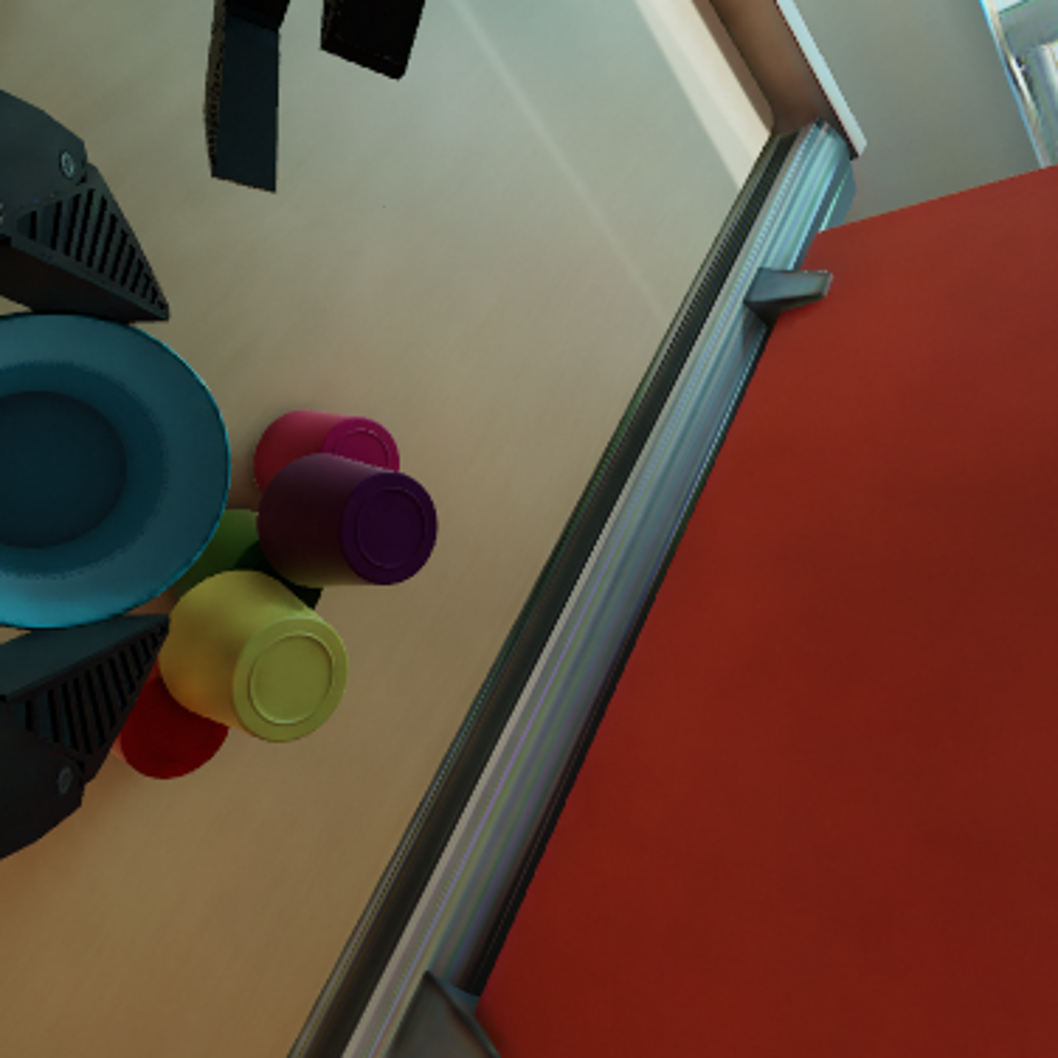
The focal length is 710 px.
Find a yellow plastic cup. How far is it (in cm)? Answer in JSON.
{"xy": [249, 679], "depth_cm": 29.9}
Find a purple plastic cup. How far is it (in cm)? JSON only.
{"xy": [310, 538], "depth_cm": 34.7}
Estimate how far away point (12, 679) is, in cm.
12.9
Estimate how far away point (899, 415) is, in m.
0.53
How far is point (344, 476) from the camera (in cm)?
35.0
